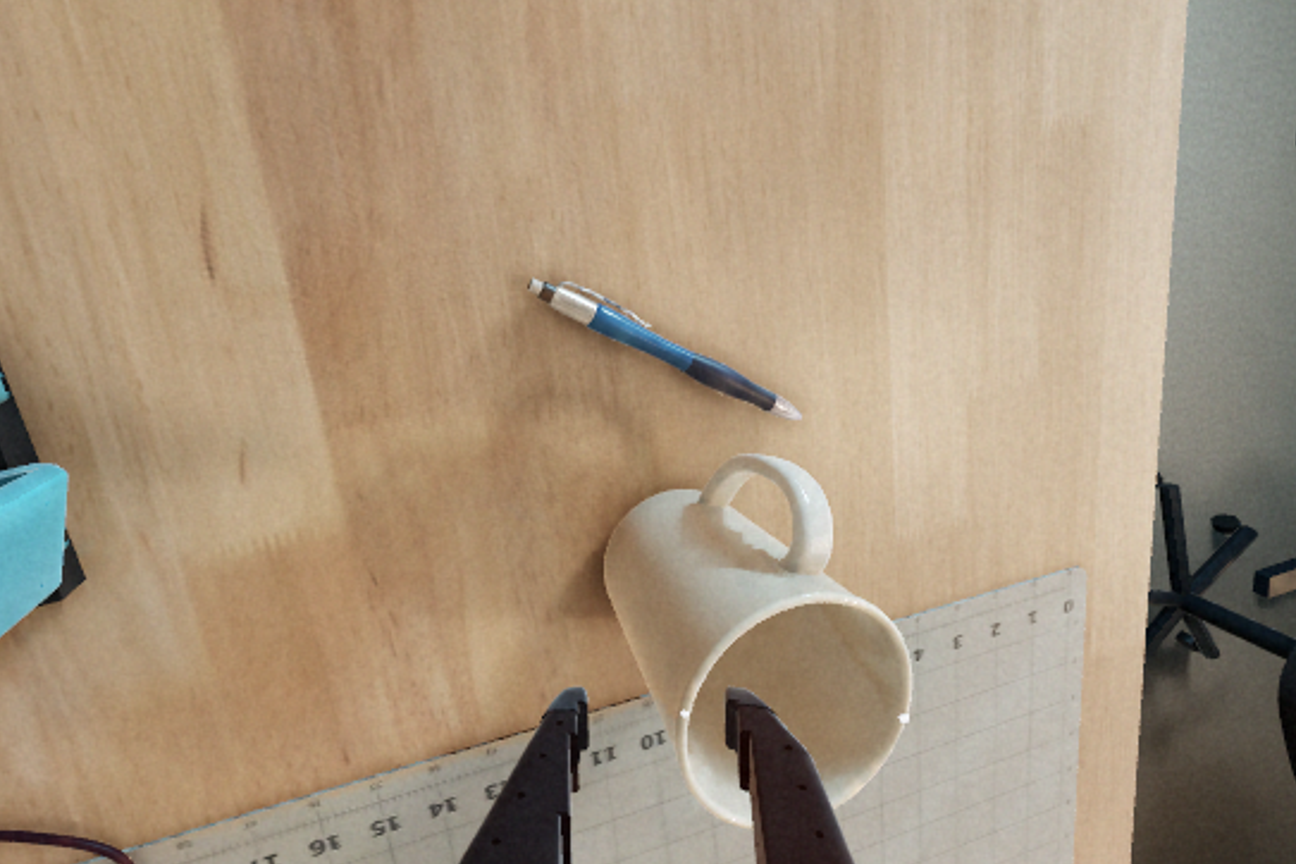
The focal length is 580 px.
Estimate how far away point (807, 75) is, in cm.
24.6
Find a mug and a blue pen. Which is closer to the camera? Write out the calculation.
Mug: at (721, 612), depth ~ 17.4 cm
Blue pen: at (590, 309), depth ~ 23.0 cm
Compare the depths: 17.4 < 23.0
Answer: mug
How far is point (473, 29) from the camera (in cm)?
21.4
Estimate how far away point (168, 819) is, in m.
0.236
